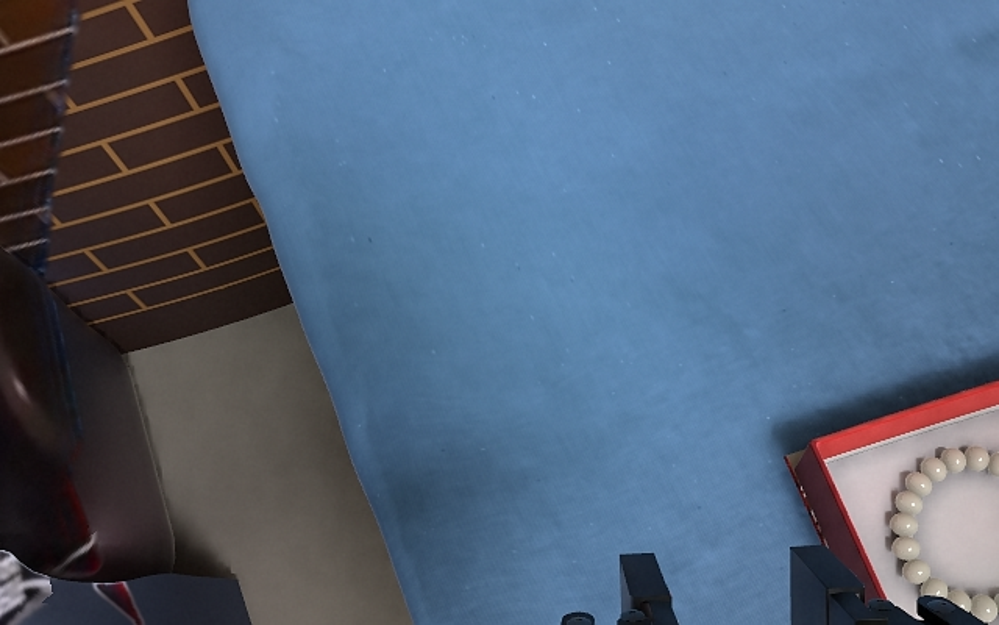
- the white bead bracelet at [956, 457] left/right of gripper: Right.
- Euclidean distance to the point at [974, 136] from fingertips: 33.8 cm.
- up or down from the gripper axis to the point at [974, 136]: Up.
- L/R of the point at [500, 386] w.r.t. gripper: Left.
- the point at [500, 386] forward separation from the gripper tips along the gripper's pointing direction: 21.6 cm.
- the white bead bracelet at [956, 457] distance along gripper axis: 17.1 cm.
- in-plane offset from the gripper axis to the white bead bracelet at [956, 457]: Right: 13.5 cm; down: 2.1 cm.
